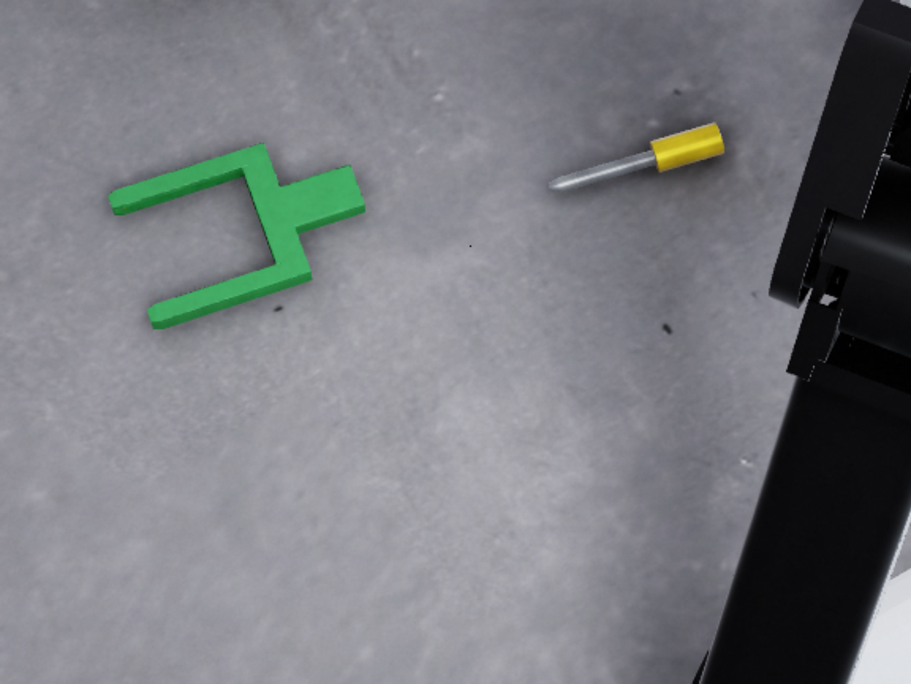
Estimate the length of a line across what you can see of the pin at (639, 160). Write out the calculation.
True span ≈ 8.3 cm
Edge pixels: (550, 187), (721, 137)
Apparent span = √((721 - 550)² + (187 - 137)²) = 178 px
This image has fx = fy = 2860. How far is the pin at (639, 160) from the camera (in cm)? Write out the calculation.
Depth = focal length · true span / apparent span = 2860 · 8.3 / 178 = 133.4 cm
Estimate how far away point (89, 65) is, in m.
1.357
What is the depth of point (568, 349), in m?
1.305
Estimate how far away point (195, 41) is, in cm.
136.3
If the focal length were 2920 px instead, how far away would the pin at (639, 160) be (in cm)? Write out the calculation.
Depth = focal length · true span / apparent span = 2920 · 8.3 / 178 = 136.2 cm
